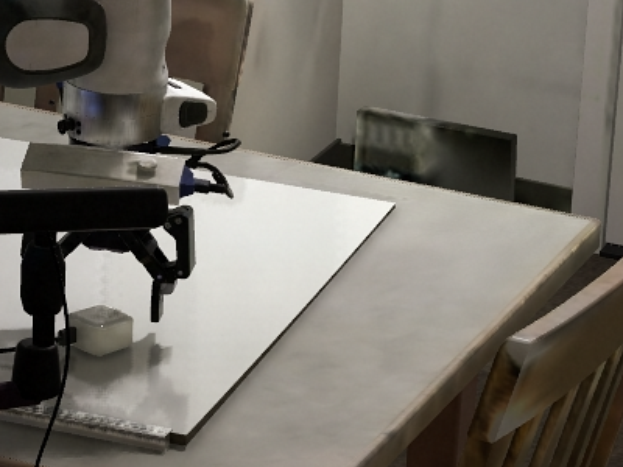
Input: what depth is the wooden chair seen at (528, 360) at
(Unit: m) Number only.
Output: 2.52
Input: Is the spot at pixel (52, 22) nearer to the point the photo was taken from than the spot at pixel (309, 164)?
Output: Yes
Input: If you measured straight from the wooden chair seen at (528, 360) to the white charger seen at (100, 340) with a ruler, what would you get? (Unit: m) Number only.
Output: 0.42
